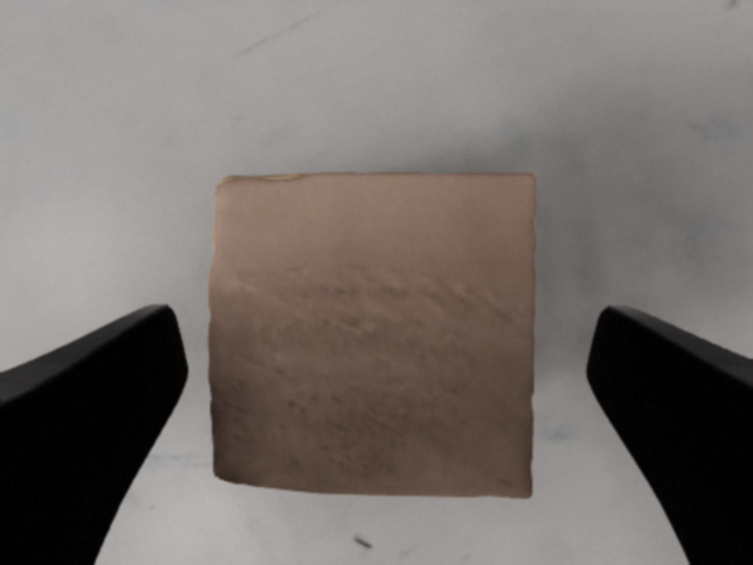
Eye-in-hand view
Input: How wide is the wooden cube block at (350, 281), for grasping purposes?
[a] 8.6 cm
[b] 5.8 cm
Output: b
